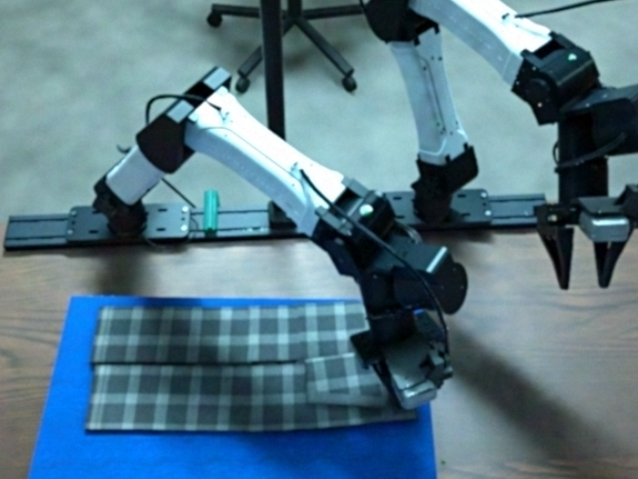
Seen from the camera, the point at (515, 390) lies at a depth of 1044 millimetres.
The point at (534, 139) appears at a camera distance of 2326 millimetres.
The point at (473, 398) appears at a camera distance of 1036 millimetres.
Checking the point at (370, 12) against the point at (543, 163), the farther from the camera turns out to be the point at (543, 163).
Comparing how far the point at (601, 103) and the point at (176, 306) are from the camera, the farther is the point at (176, 306).
The point at (534, 139) and the point at (601, 103) are 1616 millimetres apart.
